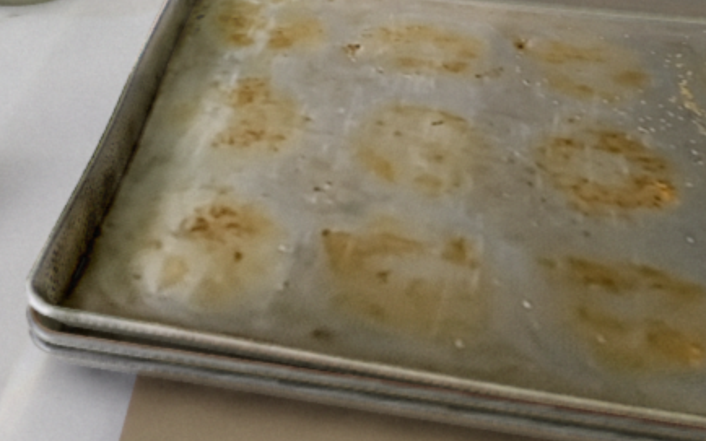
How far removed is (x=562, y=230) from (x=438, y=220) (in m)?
0.075

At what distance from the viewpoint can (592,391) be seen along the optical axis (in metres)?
0.491

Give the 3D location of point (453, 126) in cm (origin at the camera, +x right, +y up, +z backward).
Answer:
(6.8, 6.6, -66.1)

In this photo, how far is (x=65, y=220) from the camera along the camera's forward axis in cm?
50.8

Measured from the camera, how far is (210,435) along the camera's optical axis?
0.475 meters

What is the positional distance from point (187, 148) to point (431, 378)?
9.60 inches

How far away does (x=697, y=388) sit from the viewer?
50.0 cm

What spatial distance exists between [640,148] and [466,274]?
18.9 cm

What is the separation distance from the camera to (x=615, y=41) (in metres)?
0.764

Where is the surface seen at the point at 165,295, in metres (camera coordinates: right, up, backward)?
(-0.103, -0.041, -0.504)

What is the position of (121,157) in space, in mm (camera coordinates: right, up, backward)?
(-148, 40, -584)

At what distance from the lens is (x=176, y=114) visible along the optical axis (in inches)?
24.98

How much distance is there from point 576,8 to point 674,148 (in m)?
0.186

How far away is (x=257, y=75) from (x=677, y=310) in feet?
1.060

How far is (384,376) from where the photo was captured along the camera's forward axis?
18.60 inches

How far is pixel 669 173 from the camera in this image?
64.2 cm

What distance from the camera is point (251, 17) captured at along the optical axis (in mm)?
741

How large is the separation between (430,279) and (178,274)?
14.3 centimetres
